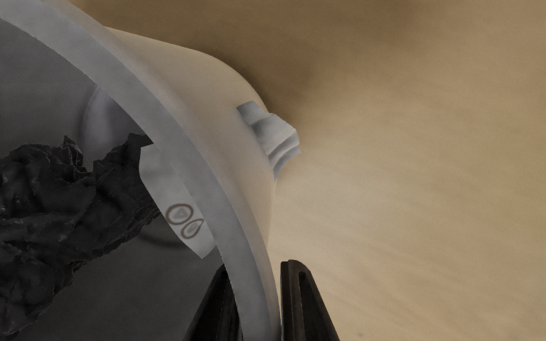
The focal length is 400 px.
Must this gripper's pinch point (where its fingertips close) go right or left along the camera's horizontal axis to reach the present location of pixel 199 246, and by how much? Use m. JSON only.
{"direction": "left", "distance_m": 0.046}

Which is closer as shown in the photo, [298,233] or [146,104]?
[146,104]

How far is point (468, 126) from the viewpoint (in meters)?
0.322

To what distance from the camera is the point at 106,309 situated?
28.7cm

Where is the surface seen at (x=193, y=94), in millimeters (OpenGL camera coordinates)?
(-31, 29, -154)

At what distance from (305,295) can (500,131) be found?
26.7 centimetres

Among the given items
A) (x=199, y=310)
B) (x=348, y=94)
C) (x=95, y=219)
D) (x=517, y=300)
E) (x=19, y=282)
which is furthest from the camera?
(x=517, y=300)

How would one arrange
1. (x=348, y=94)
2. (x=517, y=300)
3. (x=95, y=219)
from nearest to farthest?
(x=95, y=219), (x=348, y=94), (x=517, y=300)

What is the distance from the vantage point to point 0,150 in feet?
0.894

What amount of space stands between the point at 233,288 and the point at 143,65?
0.202ft

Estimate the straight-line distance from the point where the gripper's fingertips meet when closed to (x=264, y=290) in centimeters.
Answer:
4.3

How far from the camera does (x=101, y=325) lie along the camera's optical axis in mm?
272

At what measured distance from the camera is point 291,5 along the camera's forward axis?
32.0 cm

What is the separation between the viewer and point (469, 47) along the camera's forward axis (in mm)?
308

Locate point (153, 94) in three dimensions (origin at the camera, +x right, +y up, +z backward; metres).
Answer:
(-0.028, 0.018, -0.094)

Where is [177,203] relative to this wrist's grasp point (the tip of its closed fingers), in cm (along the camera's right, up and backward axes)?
(-5.0, 1.9, -7.6)

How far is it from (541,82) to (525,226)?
0.393 feet

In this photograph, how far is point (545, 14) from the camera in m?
0.295

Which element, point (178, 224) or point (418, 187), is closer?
point (178, 224)

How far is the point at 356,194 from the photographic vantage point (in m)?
0.350

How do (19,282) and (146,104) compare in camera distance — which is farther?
(19,282)

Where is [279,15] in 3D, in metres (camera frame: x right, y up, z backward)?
(0.005, 0.127, -0.323)

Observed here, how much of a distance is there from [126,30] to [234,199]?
0.302 metres

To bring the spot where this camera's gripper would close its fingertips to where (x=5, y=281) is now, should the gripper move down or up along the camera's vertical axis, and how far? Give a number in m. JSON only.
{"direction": "down", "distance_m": 0.020}

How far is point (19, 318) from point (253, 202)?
14.4 cm

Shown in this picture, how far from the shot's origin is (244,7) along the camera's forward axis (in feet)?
1.069

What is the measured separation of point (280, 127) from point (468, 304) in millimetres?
265
